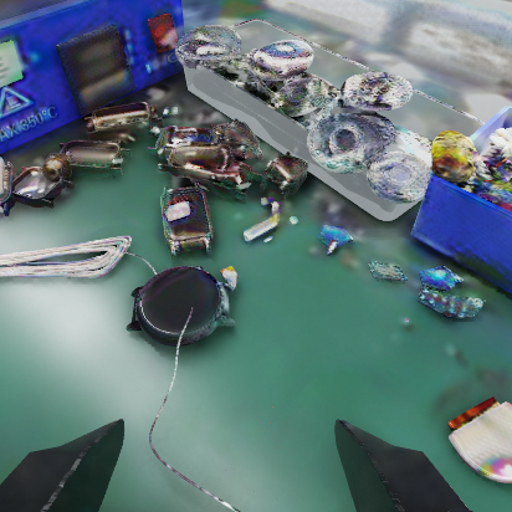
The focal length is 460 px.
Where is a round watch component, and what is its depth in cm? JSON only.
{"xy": [365, 92], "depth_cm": 32.9}
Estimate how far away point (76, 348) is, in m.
0.232
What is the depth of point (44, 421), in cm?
20.6
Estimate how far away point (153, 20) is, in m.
0.372
